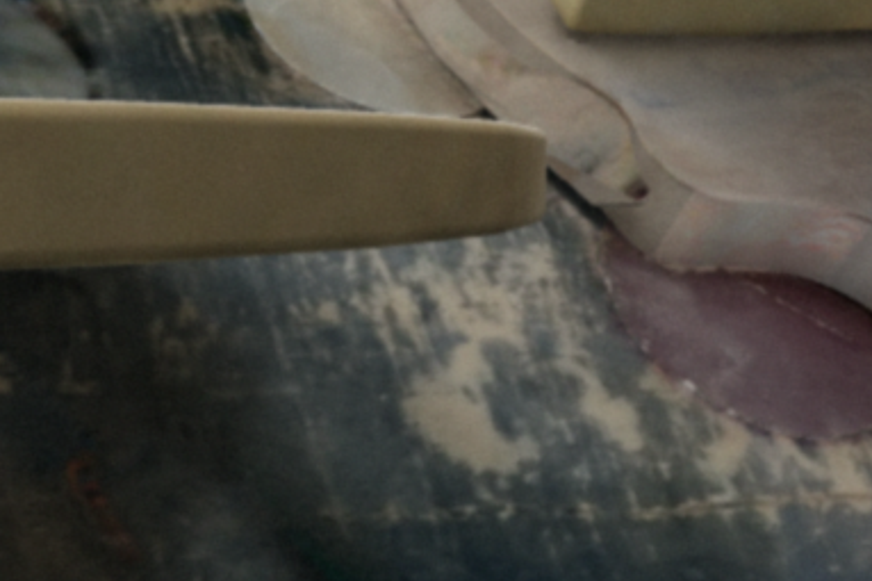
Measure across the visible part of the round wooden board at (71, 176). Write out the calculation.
Physical size: about 2.2 cm
Edges: (71, 100), (71, 266)
Size in pixels = 266 - 100 = 166 px
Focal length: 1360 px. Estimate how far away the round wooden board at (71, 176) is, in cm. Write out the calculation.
Distance = focal length * physical size / size in pixels = 1360 * 2.2 / 166 = 18.0 cm
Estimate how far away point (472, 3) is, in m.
0.558
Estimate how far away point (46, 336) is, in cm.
42.2
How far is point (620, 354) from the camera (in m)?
0.487
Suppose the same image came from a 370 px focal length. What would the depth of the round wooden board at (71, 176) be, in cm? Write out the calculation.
Distance = focal length * physical size / size in pixels = 370 * 2.2 / 166 = 4.9 cm
